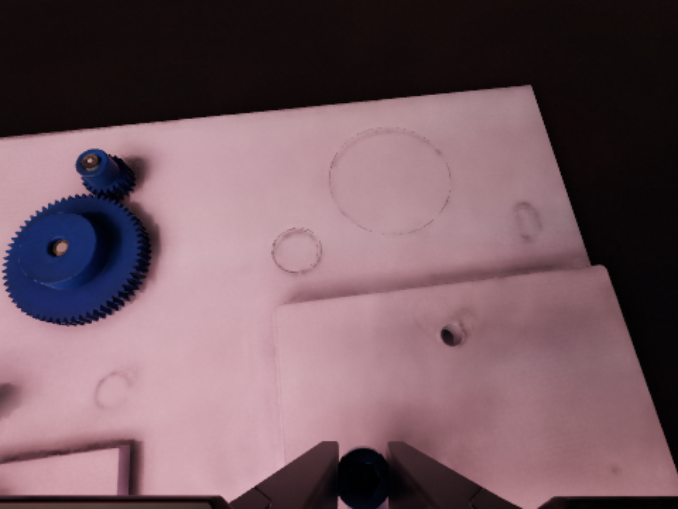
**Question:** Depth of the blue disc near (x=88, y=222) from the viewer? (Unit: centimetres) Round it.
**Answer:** About 19 centimetres from the camera.

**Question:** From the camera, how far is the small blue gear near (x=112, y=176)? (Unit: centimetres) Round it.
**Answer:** Maybe 20 centimetres.

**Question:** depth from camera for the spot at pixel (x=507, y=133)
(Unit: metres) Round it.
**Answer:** 0.22 metres from the camera.

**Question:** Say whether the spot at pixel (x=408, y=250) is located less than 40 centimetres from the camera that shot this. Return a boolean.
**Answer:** true

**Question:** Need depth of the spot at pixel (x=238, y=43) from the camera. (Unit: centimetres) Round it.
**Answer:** Maybe 25 centimetres.

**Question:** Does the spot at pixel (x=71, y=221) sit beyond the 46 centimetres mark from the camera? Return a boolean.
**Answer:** false

